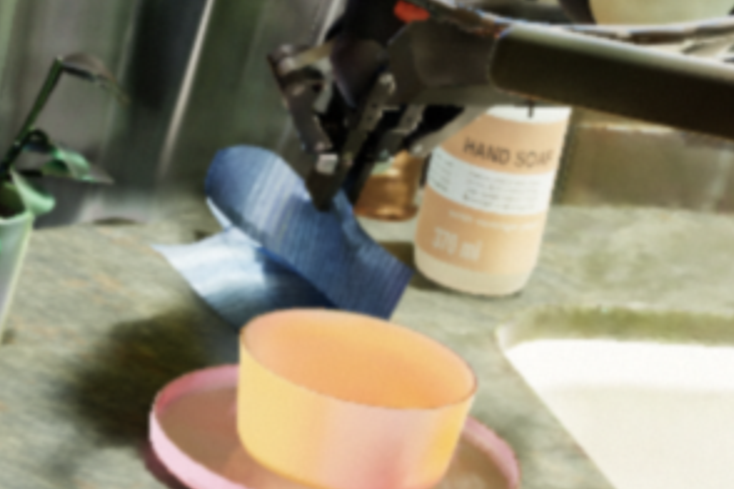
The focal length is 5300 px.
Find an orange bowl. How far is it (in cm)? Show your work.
Pixel: (373, 385)
Endpoints: (239, 382), (461, 426)
Size in pixels = sqrt((461 - 239)^2 + (426 - 382)^2) = 226 px
Physical size ≈ 10.9 cm
Depth = focal length * physical size / size in pixels = 5300 * 10.9 / 226 = 255.6 cm
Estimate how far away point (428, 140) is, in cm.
271.8
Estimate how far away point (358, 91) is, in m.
2.67
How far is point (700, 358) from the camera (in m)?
2.91
